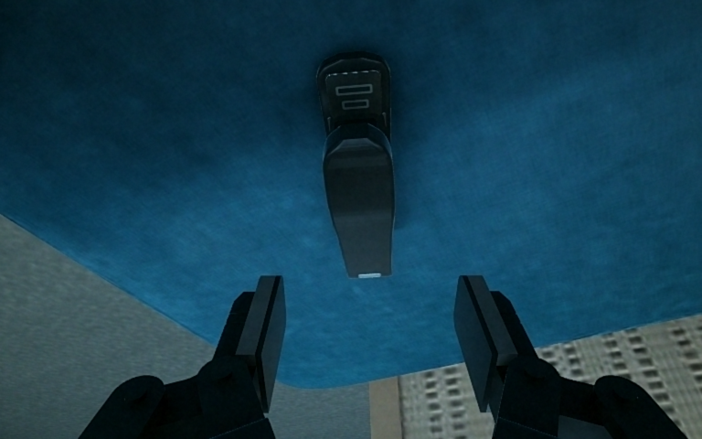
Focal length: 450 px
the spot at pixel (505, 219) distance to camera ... 27.8 cm
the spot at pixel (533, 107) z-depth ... 21.7 cm
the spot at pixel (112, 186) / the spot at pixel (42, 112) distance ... 5.1 cm
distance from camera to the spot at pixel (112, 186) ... 25.3 cm
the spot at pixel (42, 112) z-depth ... 21.6 cm
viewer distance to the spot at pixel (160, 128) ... 22.4 cm
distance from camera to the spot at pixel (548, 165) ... 24.6 cm
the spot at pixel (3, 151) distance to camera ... 23.3 cm
